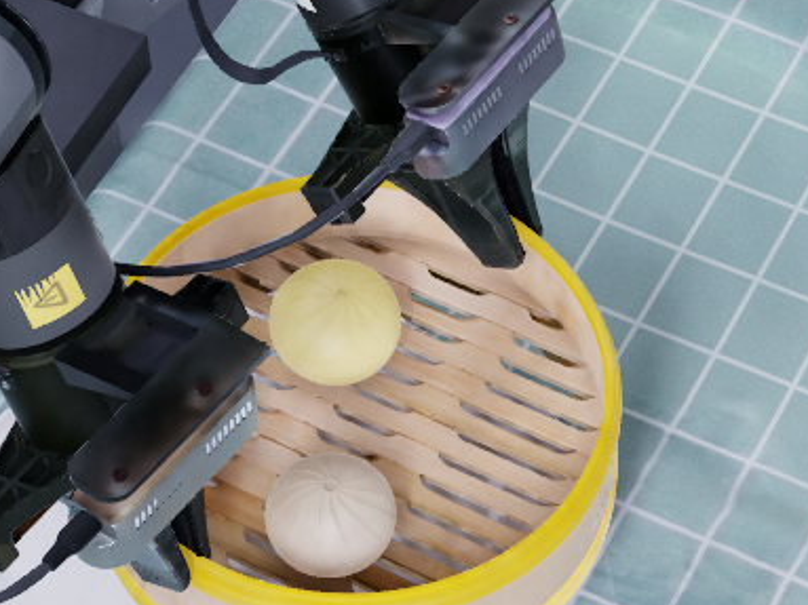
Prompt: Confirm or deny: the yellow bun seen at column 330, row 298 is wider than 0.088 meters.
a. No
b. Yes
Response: a.

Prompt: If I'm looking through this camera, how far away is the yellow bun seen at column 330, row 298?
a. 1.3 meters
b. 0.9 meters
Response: a.

